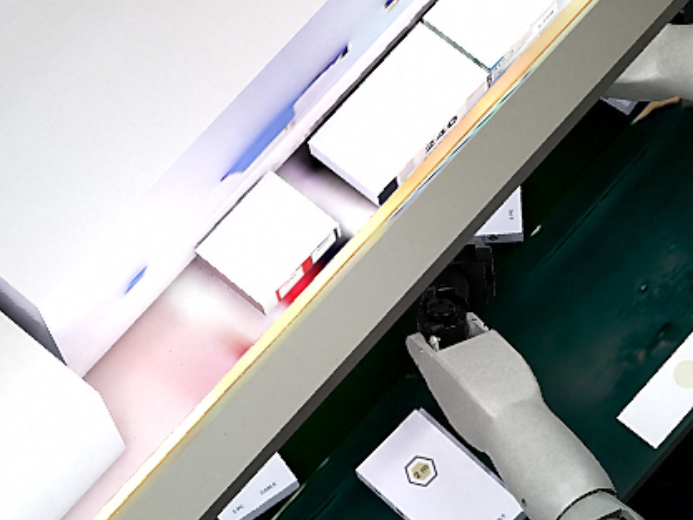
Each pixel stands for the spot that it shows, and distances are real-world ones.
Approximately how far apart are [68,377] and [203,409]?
22.5 centimetres

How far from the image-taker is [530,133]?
351.4 cm

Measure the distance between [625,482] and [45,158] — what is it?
959mm

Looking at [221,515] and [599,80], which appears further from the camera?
[221,515]

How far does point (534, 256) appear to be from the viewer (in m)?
4.426

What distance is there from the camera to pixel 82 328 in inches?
150.44

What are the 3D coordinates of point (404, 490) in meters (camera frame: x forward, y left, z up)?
(4.264, -0.073, -0.288)

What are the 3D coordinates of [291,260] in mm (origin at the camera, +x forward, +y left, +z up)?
(3904, 63, 0)

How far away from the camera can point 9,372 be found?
3725 mm

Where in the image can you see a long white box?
(427, 63)

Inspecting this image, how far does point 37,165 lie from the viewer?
3748 millimetres

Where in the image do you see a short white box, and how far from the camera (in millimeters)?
(484, 29), 3984 millimeters

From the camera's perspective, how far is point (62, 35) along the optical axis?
149.78 inches

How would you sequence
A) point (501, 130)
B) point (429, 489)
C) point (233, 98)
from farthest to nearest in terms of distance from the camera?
point (429, 489), point (233, 98), point (501, 130)

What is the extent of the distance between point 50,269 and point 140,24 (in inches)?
11.99

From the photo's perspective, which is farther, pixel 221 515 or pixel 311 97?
pixel 221 515

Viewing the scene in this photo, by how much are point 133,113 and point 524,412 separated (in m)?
0.644

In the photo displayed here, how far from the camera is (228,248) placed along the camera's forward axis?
3.917m

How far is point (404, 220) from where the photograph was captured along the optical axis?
349.3cm
